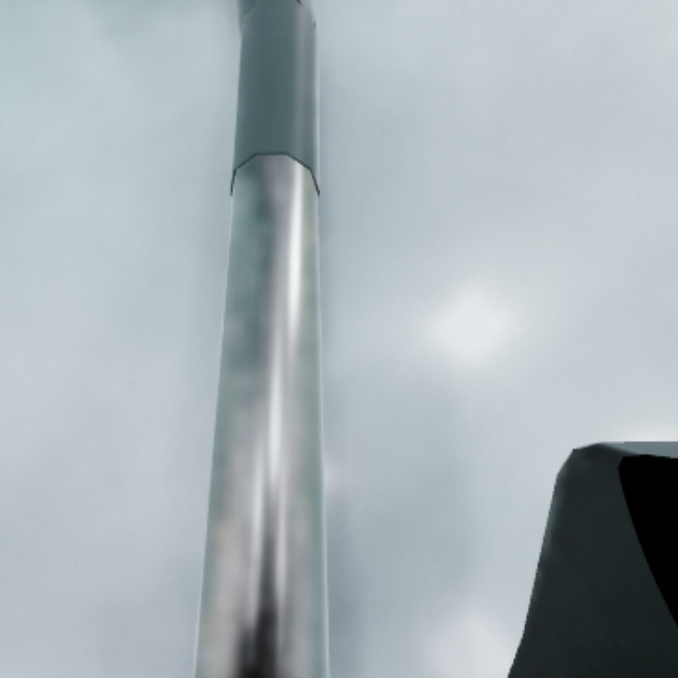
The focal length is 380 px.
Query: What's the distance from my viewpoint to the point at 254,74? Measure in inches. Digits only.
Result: 6.3
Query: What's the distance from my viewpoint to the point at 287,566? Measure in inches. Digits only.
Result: 2.9
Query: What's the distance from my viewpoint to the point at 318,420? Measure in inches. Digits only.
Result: 4.0
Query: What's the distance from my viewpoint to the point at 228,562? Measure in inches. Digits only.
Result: 2.9
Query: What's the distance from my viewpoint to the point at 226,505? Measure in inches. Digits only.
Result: 3.1
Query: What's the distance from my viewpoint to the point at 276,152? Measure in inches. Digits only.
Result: 5.5
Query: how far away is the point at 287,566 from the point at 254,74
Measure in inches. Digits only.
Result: 6.7
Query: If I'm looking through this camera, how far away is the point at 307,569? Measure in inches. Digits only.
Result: 3.0
